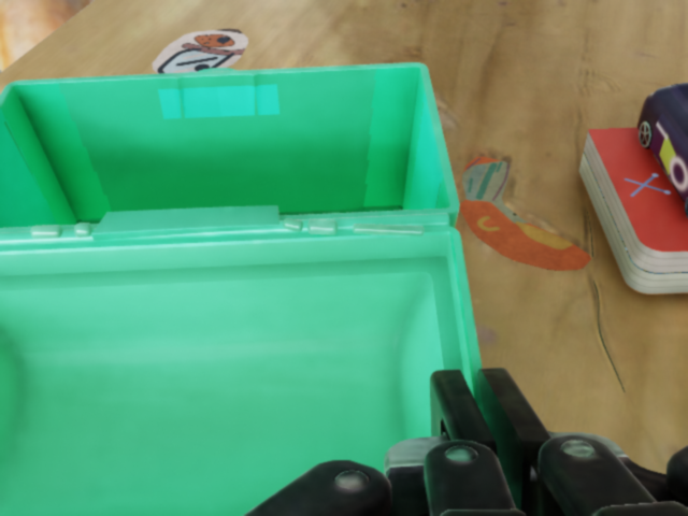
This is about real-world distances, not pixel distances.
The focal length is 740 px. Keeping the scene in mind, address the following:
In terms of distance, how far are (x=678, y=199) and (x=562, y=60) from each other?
136mm

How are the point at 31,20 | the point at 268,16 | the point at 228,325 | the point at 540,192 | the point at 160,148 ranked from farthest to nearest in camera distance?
1. the point at 31,20
2. the point at 268,16
3. the point at 540,192
4. the point at 160,148
5. the point at 228,325

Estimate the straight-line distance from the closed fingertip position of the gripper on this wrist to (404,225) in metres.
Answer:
0.049

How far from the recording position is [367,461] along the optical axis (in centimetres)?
19.3

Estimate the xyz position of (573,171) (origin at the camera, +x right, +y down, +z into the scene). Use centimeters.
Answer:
(9.3, -3.5, 30.0)

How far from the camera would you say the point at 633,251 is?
0.244 meters

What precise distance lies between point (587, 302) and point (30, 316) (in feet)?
0.570

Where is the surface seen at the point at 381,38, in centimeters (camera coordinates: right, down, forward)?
(2.0, -11.6, 38.8)

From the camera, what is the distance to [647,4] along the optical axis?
1.331 feet

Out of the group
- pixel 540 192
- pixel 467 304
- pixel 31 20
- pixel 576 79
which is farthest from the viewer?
pixel 31 20

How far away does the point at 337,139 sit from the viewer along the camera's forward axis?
26.0 centimetres

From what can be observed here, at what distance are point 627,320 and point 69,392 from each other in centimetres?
17.4

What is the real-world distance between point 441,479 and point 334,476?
0.053 ft

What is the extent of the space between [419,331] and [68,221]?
15.0cm

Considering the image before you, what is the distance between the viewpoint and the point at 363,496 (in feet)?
0.351

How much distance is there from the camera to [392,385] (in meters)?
0.205

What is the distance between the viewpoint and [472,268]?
261 mm

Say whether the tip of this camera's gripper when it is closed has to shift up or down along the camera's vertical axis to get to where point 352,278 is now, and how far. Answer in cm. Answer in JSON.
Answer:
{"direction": "up", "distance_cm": 2.8}

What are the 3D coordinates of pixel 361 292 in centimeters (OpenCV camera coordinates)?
(0.5, 0.9, 19.8)

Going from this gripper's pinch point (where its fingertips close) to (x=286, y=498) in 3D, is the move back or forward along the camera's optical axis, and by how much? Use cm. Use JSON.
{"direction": "back", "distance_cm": 5.7}

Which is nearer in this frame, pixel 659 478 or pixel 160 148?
pixel 659 478

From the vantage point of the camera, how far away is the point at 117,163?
265 millimetres

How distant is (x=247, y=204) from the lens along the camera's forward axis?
0.278 m

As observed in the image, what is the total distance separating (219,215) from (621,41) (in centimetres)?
27.5

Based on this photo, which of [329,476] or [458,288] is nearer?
[329,476]

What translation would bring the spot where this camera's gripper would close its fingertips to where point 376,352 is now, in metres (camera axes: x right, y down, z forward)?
(-0.018, -0.007, 0.044)

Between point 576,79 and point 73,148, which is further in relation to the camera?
point 576,79
